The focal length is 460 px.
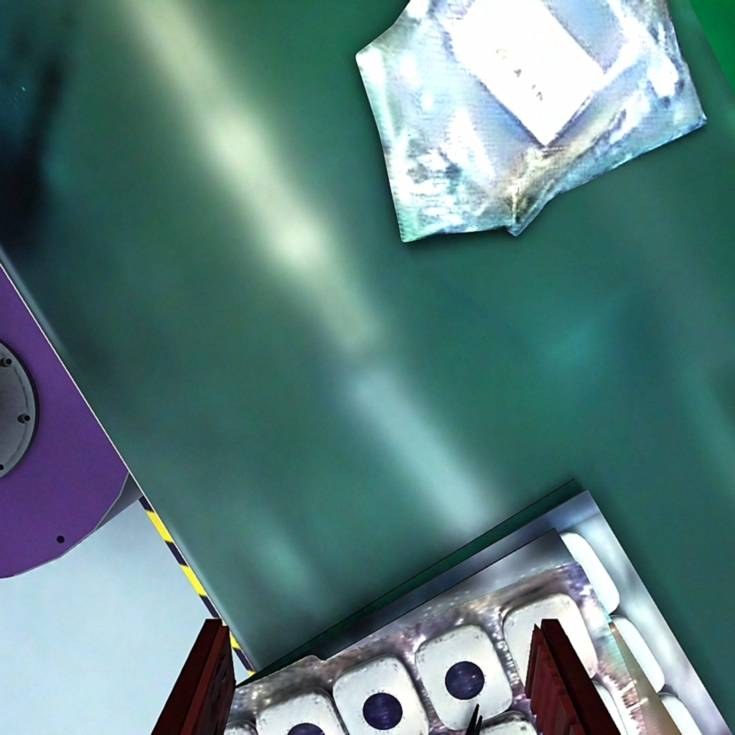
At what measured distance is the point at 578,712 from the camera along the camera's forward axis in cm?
9.4

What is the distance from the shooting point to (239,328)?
0.761 ft

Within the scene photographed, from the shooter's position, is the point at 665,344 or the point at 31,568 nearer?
the point at 665,344

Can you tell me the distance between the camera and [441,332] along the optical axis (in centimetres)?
23.3

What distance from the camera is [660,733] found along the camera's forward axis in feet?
0.74

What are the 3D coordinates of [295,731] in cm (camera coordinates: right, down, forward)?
(-3.4, 17.0, 21.5)

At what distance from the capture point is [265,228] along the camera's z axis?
228 mm

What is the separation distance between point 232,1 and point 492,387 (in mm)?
225

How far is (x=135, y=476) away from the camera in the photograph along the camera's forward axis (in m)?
0.24

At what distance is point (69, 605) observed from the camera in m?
1.06

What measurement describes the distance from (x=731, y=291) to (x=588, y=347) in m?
0.08

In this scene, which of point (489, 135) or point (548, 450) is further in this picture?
point (548, 450)

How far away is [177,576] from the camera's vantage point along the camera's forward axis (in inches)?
41.58

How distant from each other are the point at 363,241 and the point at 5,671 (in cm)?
142.0

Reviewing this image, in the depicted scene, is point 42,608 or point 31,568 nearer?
point 31,568

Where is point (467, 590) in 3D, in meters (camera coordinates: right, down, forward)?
(0.048, 0.106, 0.219)
